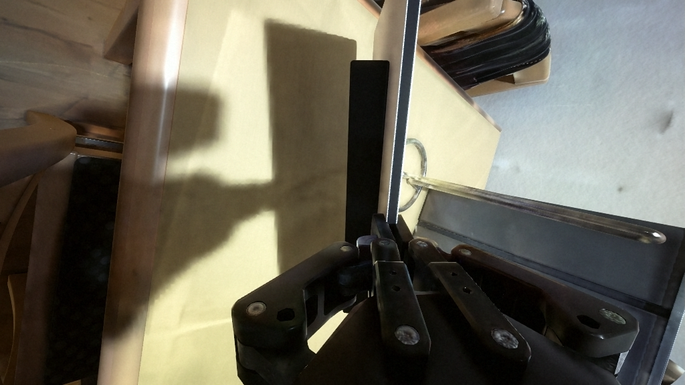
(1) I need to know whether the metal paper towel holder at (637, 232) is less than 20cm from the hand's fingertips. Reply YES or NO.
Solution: NO
